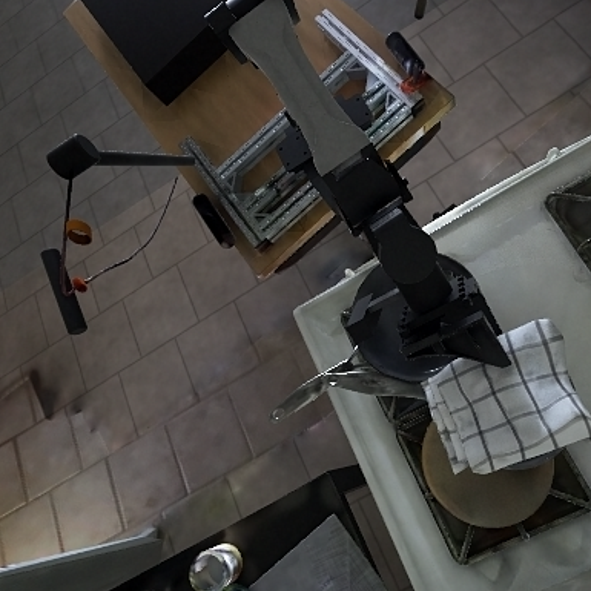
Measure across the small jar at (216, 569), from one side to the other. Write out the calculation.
True span ≈ 7.5 cm
Edge pixels: (206, 549), (224, 586)
Apparent span = √((224 - 206)² + (586 - 549)²) = 41 px
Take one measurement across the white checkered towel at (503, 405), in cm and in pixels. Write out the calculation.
True span ≈ 16.8 cm
Edge pixels: (439, 432), (569, 379)
Apparent span = √((569 - 439)² + (432 - 379)²) = 140 px
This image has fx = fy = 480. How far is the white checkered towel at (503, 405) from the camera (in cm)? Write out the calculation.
Distance from the camera = focal length × true span / apparent span = 480 × 16.8 / 140 = 57.6 cm
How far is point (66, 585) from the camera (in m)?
1.430
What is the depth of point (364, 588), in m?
0.885
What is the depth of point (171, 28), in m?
1.268
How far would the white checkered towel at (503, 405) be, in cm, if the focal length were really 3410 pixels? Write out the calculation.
Distance from the camera = focal length × true span / apparent span = 3410 × 16.8 / 140 = 409.2 cm
